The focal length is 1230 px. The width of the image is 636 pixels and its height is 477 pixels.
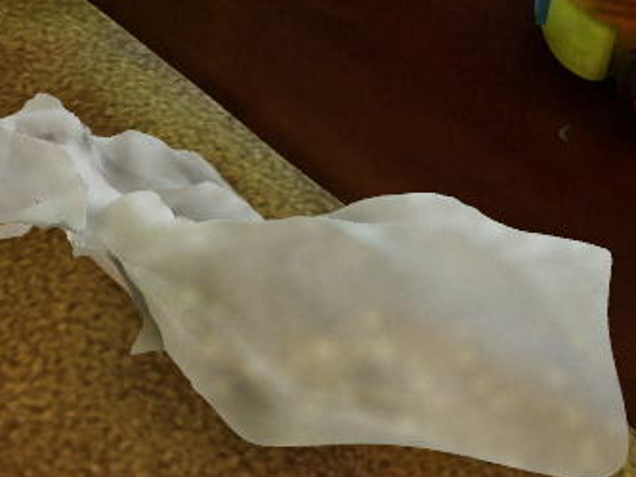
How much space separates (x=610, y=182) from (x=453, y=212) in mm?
135

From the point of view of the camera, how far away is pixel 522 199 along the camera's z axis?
0.370m

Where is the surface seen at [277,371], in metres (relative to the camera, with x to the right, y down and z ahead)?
(-0.008, 0.028, 0.261)

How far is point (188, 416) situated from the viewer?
0.991 feet

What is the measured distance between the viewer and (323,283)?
25.2 cm

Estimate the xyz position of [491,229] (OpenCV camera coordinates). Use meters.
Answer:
(0.036, -0.002, 0.251)

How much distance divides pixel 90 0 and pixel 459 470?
0.222m

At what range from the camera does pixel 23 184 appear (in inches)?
11.74

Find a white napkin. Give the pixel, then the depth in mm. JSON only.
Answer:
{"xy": [365, 338], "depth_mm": 250}

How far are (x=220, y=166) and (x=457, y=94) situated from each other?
0.089m

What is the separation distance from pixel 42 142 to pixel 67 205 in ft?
0.129

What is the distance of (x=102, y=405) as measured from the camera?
30.1 centimetres

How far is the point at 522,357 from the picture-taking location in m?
0.239

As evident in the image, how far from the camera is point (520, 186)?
0.374 m

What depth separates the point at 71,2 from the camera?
40.9cm
